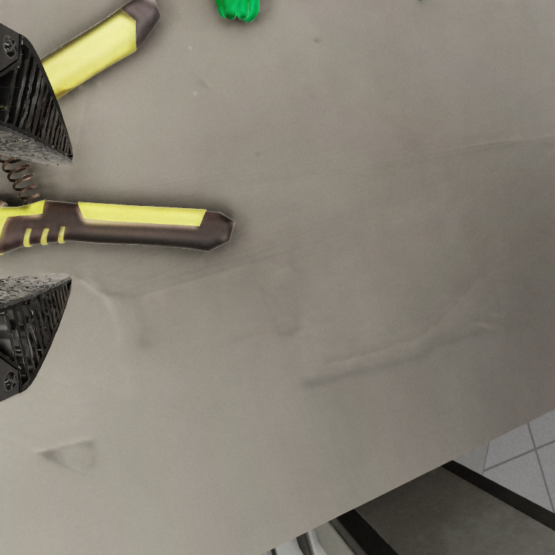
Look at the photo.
Input: I want to know how far point 256,71 is from the camera. Answer in inches. Just the number.
Output: 11.3
Input: Camera-to-point 295,300 range? Answer in inches. Just the number.
Output: 11.2
Input: What's the camera depth reading for point 2,382? Answer in inches. Just the number.
Output: 5.6
Input: How far apart, point to point, are point 2,382 and point 330,167? Answer in inches. Just the number.
Output: 7.9
